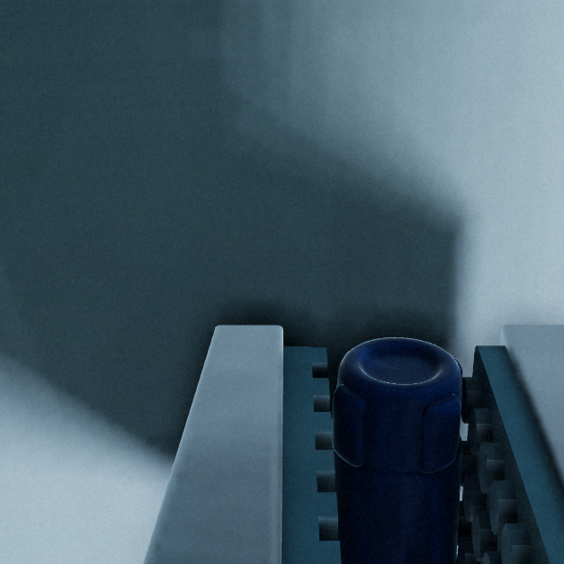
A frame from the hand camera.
Taking depth into account, pixel <238, 154> and pixel <402, 431> are 26 millimeters apart.
distance from pixel <152, 91> to pixel <329, 437> is roughly 31 millimeters
The depth of pixel <496, 94> is 82 millimeters.
The distance from pixel <0, 58> to pixel <408, 317> is 38 millimeters.
The camera sees pixel <329, 437> at a depth of 66 millimeters.
The range from the camera to pixel <238, 154> is 84 millimeters.
The z-distance from the camera to pixel <408, 317> is 89 millimeters.
